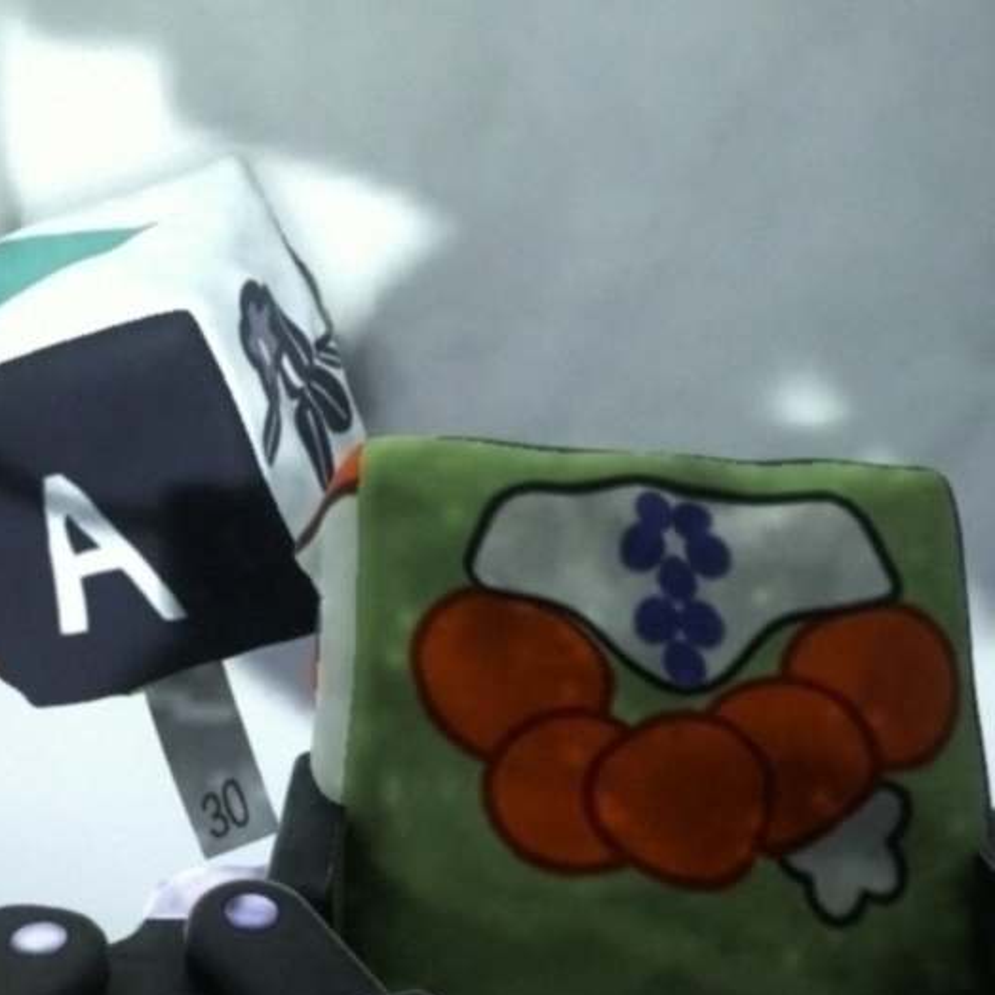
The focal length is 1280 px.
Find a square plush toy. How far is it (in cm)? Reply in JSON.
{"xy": [720, 737], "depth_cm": 14.5}
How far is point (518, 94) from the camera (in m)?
0.272
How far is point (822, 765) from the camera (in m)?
0.144
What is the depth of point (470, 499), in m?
0.155
